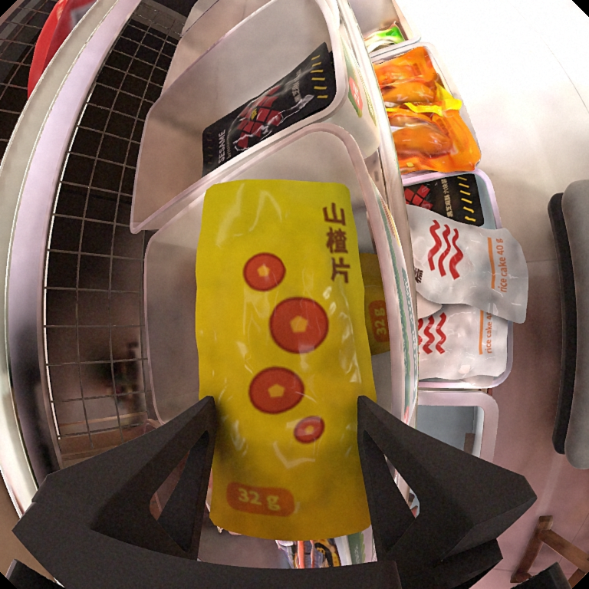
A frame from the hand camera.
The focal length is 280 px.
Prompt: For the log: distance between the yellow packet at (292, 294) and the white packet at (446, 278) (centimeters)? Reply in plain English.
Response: The vector from the yellow packet at (292, 294) to the white packet at (446, 278) has a length of 23.6 cm.

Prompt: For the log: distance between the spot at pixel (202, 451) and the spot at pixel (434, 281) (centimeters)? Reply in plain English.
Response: The vector from the spot at pixel (202, 451) to the spot at pixel (434, 281) has a length of 28.5 cm.

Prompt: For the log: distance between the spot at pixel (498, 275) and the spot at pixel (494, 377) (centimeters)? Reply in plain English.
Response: The vector from the spot at pixel (498, 275) to the spot at pixel (494, 377) has a length of 11.7 cm.

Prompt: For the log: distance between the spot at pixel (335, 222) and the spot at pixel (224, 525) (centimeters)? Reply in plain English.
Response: The vector from the spot at pixel (335, 222) to the spot at pixel (224, 525) has a length of 15.1 cm.

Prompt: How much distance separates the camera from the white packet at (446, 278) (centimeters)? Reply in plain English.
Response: The distance between the lens and the white packet at (446, 278) is 27.9 cm.

